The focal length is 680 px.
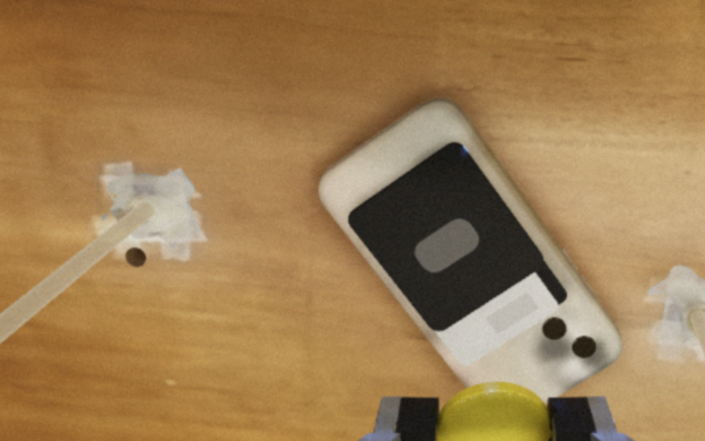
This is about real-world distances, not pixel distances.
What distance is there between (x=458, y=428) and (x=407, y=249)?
12.6cm

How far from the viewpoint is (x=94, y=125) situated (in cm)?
31.7

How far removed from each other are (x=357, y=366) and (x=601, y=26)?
0.19 meters

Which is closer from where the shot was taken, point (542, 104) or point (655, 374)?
point (542, 104)

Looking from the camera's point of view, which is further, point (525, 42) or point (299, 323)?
point (299, 323)

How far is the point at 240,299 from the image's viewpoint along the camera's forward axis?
0.33 meters

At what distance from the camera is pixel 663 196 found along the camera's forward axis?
0.28m

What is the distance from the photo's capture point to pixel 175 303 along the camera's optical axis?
341mm

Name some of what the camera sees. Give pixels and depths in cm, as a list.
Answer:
- smartphone [458, 219]: 28.5 cm

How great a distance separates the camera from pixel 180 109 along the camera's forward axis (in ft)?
1.01

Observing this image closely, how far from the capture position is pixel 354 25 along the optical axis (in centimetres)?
28.1

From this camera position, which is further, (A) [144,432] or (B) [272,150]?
(A) [144,432]

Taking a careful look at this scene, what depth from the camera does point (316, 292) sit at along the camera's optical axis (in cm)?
32.6

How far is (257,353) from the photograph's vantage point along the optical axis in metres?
0.34

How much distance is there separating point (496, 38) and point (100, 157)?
18.1cm

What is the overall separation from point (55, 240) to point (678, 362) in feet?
0.96

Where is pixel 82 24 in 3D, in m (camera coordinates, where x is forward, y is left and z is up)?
(0.302, 0.112, 0.083)

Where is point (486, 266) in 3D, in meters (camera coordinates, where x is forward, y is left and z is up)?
(0.291, -0.058, -0.020)
